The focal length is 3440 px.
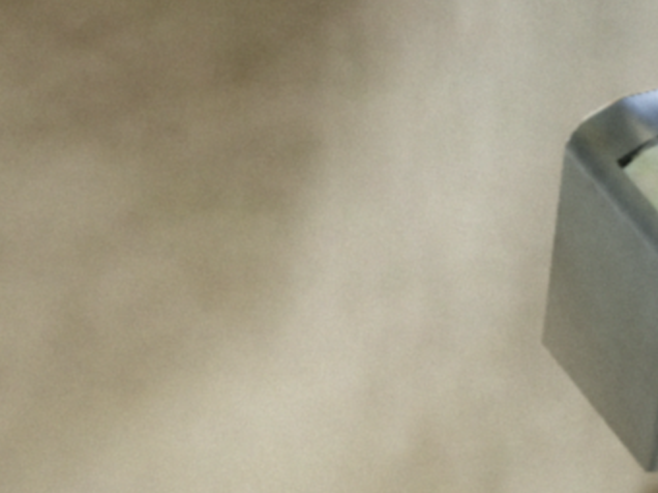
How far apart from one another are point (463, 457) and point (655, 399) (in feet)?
0.288

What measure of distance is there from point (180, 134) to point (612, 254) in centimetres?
13.8

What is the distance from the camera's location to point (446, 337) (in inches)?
21.83

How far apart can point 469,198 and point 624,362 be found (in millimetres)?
103

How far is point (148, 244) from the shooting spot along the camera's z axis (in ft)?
1.850

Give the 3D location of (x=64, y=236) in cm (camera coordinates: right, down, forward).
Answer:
(-4.3, -0.2, 56.5)

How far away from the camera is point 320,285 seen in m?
0.559

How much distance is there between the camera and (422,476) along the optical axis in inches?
21.48

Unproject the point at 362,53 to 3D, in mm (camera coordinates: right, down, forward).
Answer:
(6, -32, 577)

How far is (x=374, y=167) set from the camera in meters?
0.568

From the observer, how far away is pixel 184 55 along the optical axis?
0.579 m

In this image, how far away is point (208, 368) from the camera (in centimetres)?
55.5

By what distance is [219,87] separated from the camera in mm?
575

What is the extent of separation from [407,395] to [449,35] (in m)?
0.066

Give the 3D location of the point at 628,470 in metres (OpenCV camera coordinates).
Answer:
(0.047, 0.036, 0.545)

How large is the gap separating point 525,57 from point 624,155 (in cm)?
13.6

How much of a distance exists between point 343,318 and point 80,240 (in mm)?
46

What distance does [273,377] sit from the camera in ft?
1.816
